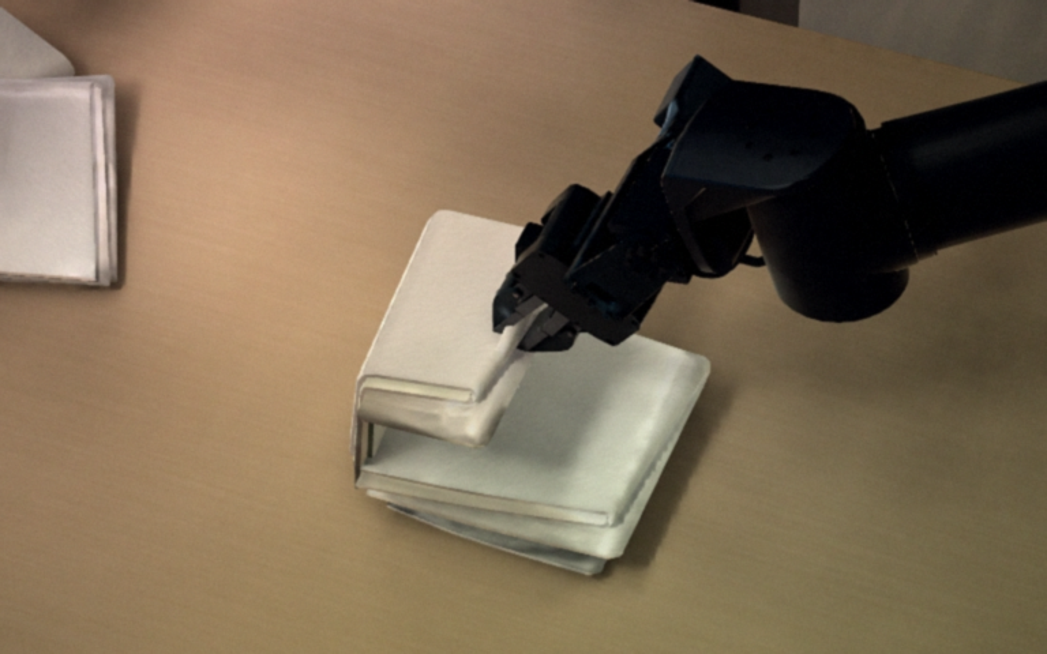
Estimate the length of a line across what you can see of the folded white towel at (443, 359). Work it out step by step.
Real span ~ 9.7 cm
Edge pixels: (377, 330), (515, 391)
Span in pixels = sqrt((515 - 377)**2 + (391 - 330)**2) = 151 px
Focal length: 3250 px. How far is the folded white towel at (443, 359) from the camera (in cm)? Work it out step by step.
Depth = focal length * real span / span in pixels = 3250 * 9.7 / 151 = 208.8 cm
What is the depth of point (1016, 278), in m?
2.170
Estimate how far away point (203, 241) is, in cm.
221.2
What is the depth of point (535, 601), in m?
2.038
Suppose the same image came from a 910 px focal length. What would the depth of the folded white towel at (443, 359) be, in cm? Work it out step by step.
Depth = focal length * real span / span in pixels = 910 * 9.7 / 151 = 58.5 cm
